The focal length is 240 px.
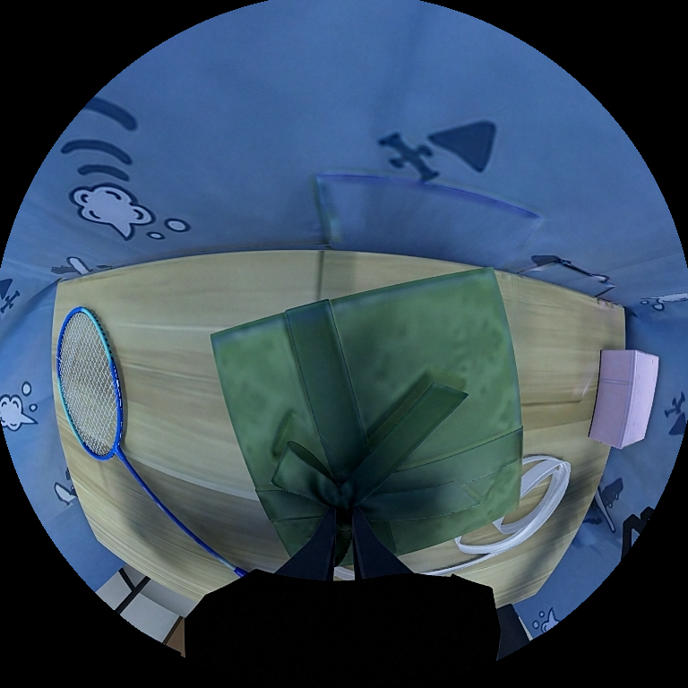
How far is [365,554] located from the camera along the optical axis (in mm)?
59

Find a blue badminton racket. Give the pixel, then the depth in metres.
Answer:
(119, 451), 0.194 metres

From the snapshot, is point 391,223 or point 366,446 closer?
point 366,446

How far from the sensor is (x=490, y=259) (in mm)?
201

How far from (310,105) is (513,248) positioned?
0.194 metres

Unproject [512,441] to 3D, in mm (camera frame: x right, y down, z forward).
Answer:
(94, 54, 105)

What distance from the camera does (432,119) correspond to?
0.211 ft

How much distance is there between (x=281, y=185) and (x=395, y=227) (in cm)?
9.5

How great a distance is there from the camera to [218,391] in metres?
0.207

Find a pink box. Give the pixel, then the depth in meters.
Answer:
[606,422], 0.171 meters

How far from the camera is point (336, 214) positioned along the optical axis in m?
0.161

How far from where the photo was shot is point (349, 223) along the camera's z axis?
174 mm

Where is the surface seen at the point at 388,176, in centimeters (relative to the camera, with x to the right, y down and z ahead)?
(2.5, -9.4, 11.3)

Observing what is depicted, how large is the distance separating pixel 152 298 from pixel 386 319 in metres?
0.258

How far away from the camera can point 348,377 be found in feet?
0.351

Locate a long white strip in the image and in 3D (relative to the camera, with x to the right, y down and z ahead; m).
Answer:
[562,480], at (0.287, 0.180, 0.189)

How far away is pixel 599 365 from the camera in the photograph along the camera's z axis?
19.9 centimetres

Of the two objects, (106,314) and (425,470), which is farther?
(106,314)

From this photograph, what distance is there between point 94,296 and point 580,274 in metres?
0.613

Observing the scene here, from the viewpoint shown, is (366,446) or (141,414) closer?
(366,446)

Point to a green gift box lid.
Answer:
(423, 461)
